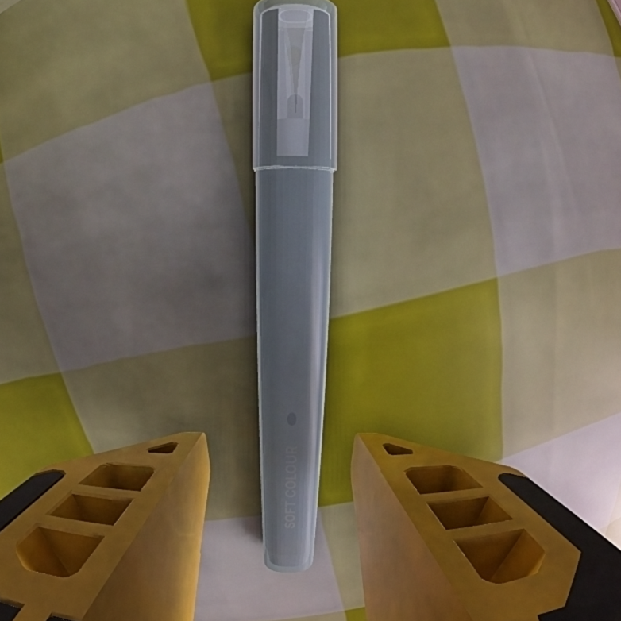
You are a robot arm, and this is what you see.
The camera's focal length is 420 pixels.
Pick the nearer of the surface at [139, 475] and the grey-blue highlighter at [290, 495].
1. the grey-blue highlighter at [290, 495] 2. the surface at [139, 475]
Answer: 2
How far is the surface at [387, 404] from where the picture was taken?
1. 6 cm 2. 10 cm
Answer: 2
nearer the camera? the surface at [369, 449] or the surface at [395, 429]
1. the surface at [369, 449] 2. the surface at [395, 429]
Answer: 1
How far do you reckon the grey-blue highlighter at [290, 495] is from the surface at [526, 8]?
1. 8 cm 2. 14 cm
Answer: 2
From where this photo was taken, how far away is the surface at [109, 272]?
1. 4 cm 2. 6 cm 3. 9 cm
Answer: 3
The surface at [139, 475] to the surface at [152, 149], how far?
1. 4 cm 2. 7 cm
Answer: 2
